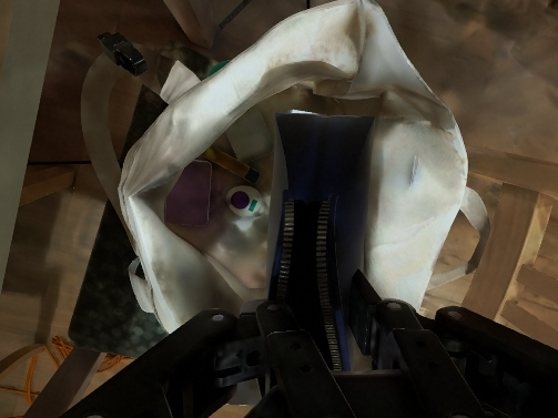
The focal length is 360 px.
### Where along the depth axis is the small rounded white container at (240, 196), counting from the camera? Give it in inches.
approx. 16.8 in

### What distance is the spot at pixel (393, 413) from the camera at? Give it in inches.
approx. 3.1 in

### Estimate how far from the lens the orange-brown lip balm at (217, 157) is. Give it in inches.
approx. 16.4 in

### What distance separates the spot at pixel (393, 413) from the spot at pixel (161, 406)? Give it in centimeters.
approx. 5.0 cm

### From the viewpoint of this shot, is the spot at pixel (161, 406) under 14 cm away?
yes

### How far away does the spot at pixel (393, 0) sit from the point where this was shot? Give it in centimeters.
approx. 83.7 cm

